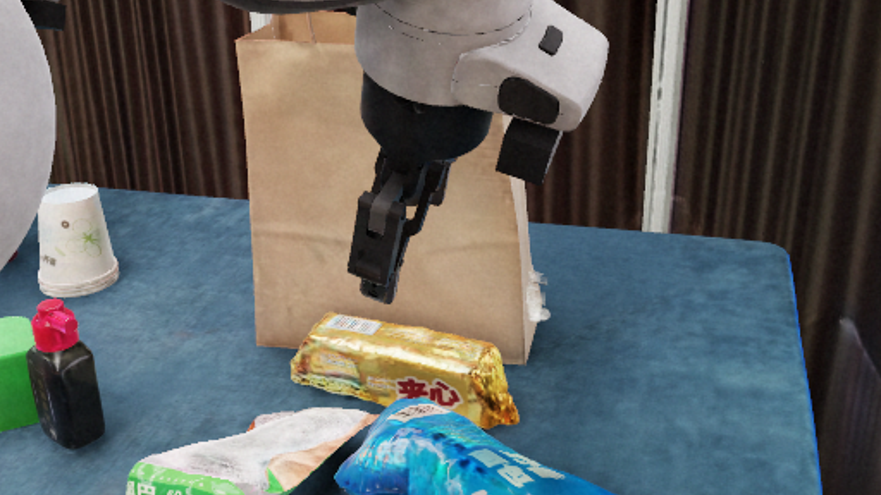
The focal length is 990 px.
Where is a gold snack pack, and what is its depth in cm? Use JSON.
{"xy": [470, 384], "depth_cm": 69.8}
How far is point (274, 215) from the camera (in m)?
0.782
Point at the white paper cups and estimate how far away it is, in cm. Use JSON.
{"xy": [73, 210], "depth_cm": 90.0}
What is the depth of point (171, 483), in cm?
57.5
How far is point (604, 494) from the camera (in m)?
0.620
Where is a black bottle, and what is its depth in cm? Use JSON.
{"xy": [55, 380], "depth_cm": 67.0}
